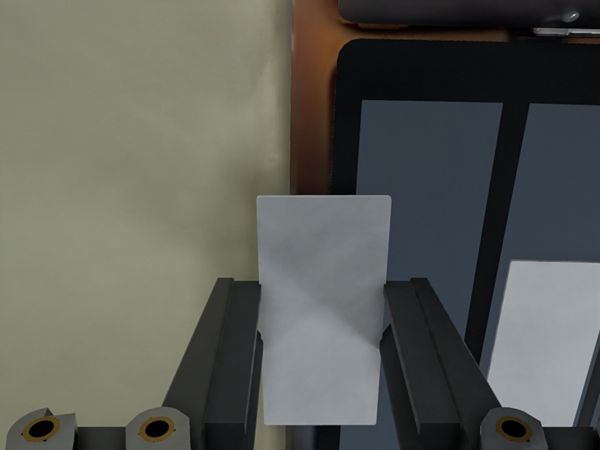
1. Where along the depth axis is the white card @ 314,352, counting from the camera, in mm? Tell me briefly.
165 millimetres from the camera.
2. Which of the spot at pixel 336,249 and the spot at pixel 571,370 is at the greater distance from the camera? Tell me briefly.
The spot at pixel 571,370.
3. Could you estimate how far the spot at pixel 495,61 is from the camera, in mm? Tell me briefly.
Around 161 millimetres.
